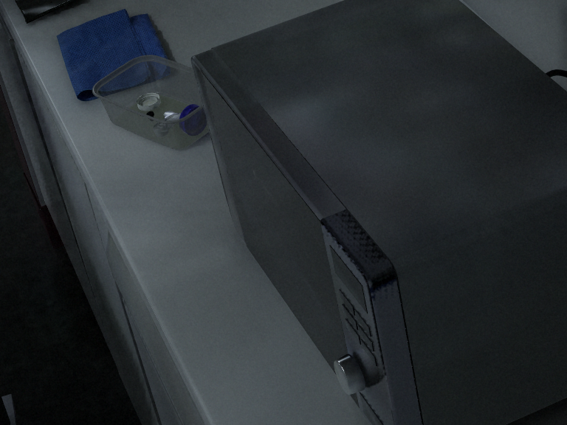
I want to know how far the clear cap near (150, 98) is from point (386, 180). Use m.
approx. 0.73 m
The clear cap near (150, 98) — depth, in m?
approx. 2.12 m
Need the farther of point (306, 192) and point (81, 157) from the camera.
point (81, 157)
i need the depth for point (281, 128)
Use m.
approx. 1.55 m
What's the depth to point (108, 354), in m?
approx. 3.12 m
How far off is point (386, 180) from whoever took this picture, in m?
approx. 1.45 m
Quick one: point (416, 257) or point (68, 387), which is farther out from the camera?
point (68, 387)
